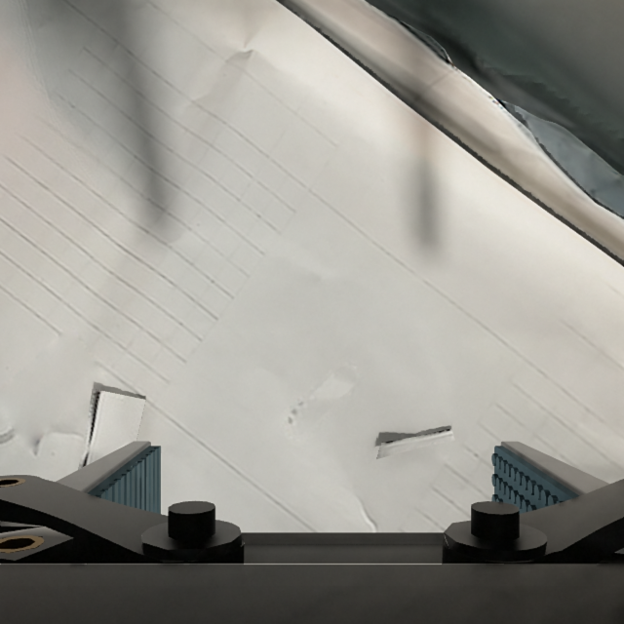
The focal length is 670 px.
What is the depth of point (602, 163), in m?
0.236
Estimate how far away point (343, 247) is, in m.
0.246
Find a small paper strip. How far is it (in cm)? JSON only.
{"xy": [438, 436], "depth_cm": 24.8}
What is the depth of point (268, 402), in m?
0.251
